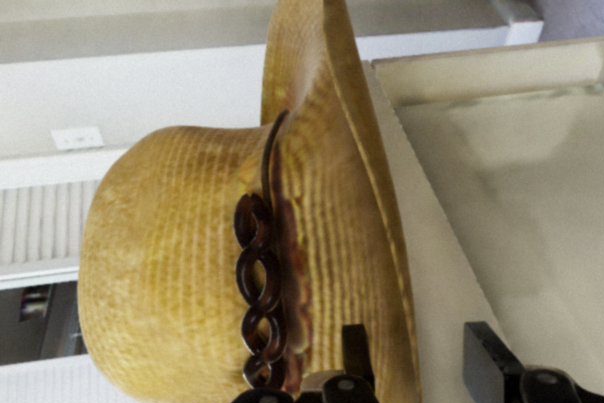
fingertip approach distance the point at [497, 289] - 6.3 cm
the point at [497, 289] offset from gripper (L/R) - 4.8 cm right
